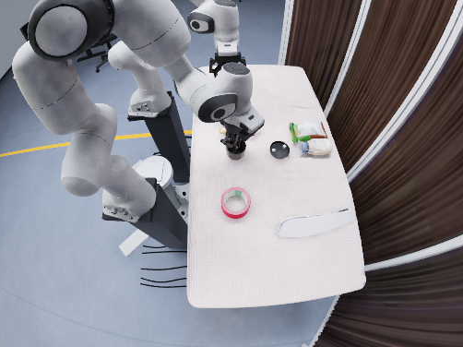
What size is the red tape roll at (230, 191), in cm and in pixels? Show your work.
Actual size ≈ 10.5 cm
Opposite edges: (235, 187), (235, 218)
Apparent size = 218 - 187 = 31 px
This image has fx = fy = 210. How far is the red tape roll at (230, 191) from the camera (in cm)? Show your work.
Depth = focal length · actual size / apparent size = 210 · 10.5 / 31 = 71.1 cm
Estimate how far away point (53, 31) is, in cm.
15.5
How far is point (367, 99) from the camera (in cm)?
83.3
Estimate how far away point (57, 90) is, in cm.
27.0
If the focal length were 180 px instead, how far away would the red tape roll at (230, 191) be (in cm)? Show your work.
Depth = focal length · actual size / apparent size = 180 · 10.5 / 31 = 61.0 cm
